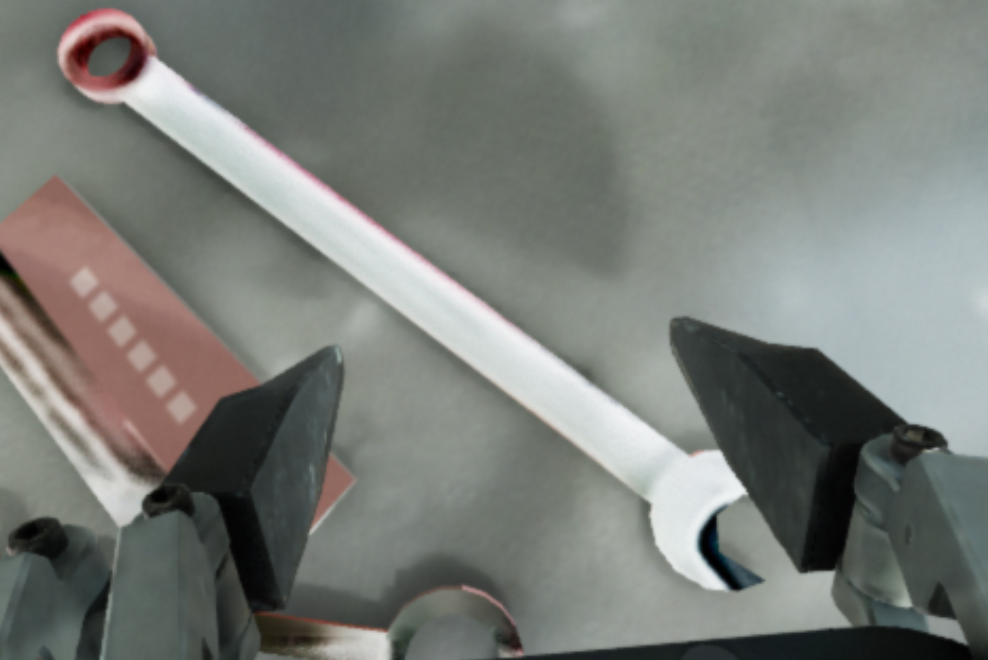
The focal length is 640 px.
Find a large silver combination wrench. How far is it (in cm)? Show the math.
Position in the image: (183, 115)
Endpoints: (81, 15), (716, 524)
Span in pixels = sqrt((716 - 81)**2 + (524 - 15)**2) = 814 px
Actual span ~ 20.7 cm
Depth = focal length * actual span / span in pixels = 640 * 20.7 / 814 = 16.3 cm
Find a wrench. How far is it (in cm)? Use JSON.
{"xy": [278, 637], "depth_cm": 14.3}
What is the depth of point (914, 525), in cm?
6.1
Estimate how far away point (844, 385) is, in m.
0.089
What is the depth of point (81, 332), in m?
0.158
